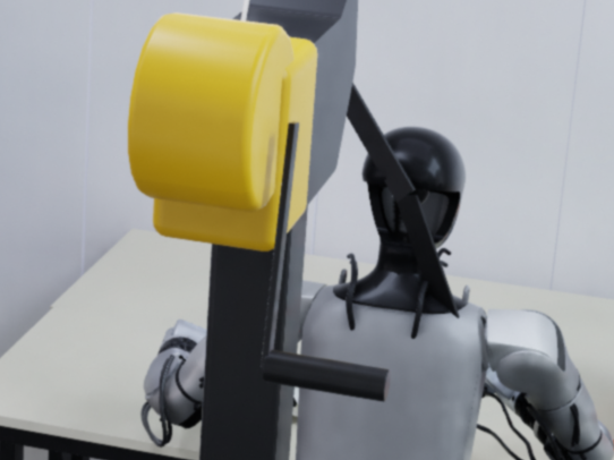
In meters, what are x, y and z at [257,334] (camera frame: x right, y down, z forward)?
(-0.041, 0.086, 1.574)

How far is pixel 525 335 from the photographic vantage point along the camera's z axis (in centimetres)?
217.1

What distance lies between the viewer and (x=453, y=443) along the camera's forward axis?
216.2 cm

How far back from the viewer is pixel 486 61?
3098 millimetres

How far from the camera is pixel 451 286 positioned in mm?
3168

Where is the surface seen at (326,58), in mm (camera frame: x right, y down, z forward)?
(16, -139, 1549)

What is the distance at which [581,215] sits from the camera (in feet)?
10.30

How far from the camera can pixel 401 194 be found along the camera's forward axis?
2117mm

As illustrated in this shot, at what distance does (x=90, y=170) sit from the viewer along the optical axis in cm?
332.2

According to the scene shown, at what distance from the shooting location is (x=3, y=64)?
3.30 metres

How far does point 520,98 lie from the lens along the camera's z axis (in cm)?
310.3

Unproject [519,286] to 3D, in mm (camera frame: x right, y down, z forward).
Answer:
(352, 93, 3190)
